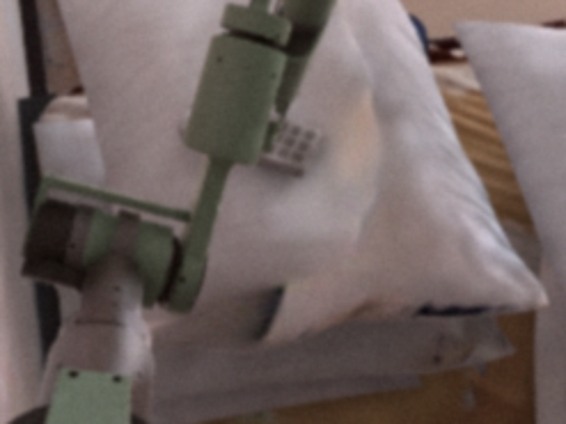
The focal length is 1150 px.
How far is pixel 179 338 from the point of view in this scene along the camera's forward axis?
48.55 inches

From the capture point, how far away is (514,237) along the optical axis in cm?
172.7

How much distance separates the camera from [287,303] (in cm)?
120.0

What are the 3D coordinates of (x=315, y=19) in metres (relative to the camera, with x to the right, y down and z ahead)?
(0.028, -0.169, 1.016)

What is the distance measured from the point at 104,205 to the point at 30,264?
0.753m

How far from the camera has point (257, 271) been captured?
1.208 m

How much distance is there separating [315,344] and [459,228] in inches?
9.49

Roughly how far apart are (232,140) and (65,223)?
0.469 ft

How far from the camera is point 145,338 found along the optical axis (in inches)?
32.24

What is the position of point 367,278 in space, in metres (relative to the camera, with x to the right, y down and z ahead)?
(0.089, 0.070, 1.208)

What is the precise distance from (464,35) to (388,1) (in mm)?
163

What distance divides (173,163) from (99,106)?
0.170 metres

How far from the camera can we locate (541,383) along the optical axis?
1527mm

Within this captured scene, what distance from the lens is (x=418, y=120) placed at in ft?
4.332

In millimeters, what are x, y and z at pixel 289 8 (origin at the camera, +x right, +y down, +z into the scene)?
(6, -179, 1013)

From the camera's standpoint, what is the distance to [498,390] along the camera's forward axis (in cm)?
155.8

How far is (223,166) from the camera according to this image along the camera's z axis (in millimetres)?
911

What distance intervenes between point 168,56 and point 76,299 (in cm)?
38.1
